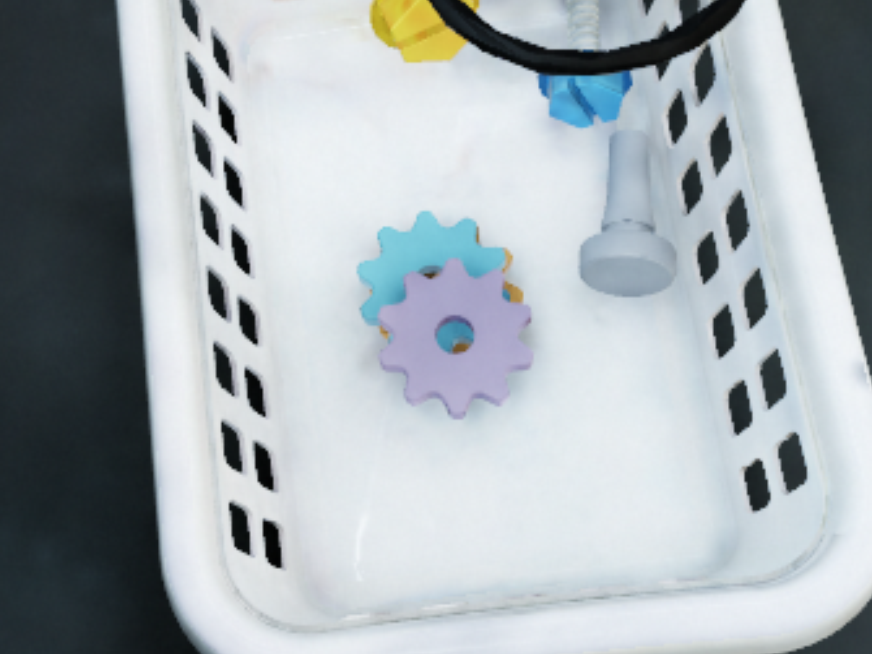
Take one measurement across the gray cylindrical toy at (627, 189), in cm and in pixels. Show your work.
Actual size ≈ 5.9 cm
Opposite edges: (627, 130), (627, 296)
Apparent size = 296 - 130 = 166 px
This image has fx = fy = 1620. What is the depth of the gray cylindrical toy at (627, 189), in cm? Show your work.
Depth = focal length × actual size / apparent size = 1620 × 5.9 / 166 = 57.6 cm
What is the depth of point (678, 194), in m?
0.56
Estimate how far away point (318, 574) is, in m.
0.55
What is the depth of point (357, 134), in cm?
60.3
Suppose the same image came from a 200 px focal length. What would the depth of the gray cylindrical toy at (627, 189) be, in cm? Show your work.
Depth = focal length × actual size / apparent size = 200 × 5.9 / 166 = 7.1 cm
